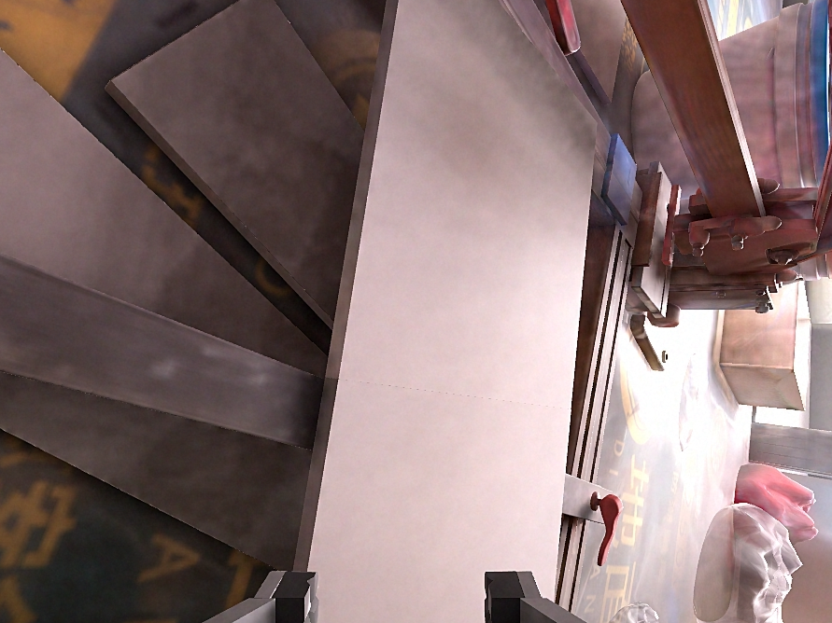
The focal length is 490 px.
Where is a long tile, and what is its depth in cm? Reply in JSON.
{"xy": [461, 246], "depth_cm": 27.3}
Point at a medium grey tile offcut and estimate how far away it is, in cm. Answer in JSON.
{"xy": [187, 99], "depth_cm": 21.9}
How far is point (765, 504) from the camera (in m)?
1.087
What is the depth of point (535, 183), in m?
0.333
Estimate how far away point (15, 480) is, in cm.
18.5
